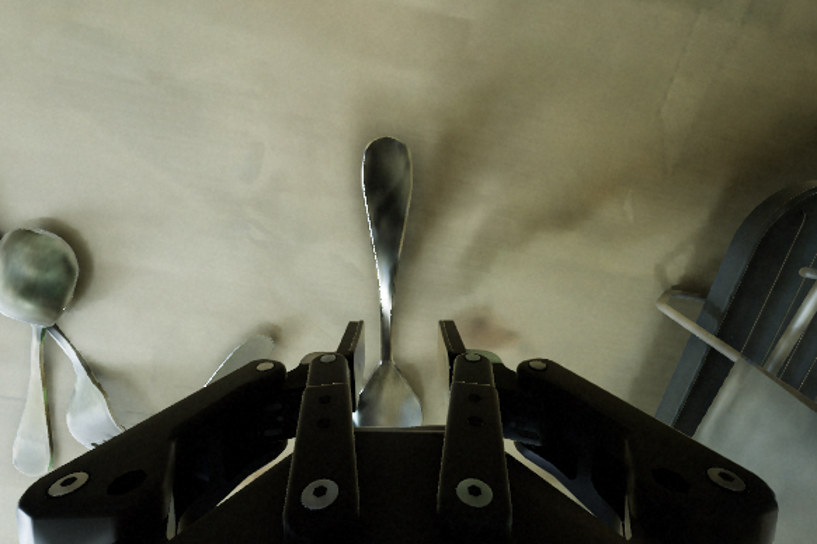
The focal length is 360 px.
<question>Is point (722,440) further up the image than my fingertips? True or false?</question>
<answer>False.</answer>
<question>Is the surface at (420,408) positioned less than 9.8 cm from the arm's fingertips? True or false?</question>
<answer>true</answer>
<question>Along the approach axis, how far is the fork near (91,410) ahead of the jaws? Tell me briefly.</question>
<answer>2.1 cm or so.</answer>
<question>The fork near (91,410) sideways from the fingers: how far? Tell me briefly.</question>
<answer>About 16.2 cm left.</answer>
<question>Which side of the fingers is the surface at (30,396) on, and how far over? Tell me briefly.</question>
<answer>It's 20.3 cm left.</answer>
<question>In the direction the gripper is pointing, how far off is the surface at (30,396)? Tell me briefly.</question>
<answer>That'd be 3.0 cm.</answer>
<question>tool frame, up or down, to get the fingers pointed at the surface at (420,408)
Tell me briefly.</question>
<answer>Move the gripper down.</answer>
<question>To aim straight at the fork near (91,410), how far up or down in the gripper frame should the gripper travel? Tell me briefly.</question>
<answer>Jog 4.6 cm down.</answer>
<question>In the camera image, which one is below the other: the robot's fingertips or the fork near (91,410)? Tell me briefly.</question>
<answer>The fork near (91,410) appears below the robot's fingertips in the camera image.</answer>
